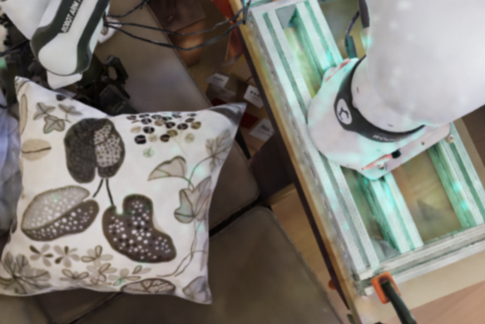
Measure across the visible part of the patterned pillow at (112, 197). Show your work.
Actual span ~ 35.2 cm
Endpoints: (22, 187), (208, 209)
Apparent span = sqrt((208 - 22)**2 + (209 - 187)**2) = 187 px
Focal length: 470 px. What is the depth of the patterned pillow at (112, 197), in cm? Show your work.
Distance = focal length * actual span / apparent span = 470 * 35.2 / 187 = 88.5 cm
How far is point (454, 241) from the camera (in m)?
0.700
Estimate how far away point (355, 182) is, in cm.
74.9
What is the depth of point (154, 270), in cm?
88.6
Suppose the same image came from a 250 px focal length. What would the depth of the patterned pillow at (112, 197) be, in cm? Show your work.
Distance = focal length * actual span / apparent span = 250 * 35.2 / 187 = 47.1 cm
